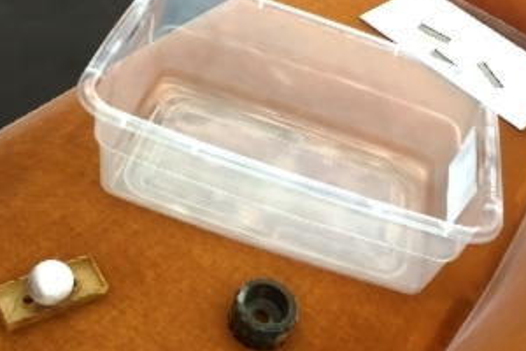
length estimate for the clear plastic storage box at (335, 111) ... 402 mm
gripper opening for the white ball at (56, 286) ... 35 mm
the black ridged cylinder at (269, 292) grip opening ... 59 mm
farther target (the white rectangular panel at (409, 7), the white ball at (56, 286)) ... the white rectangular panel
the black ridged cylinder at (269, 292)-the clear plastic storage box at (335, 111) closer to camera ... the black ridged cylinder
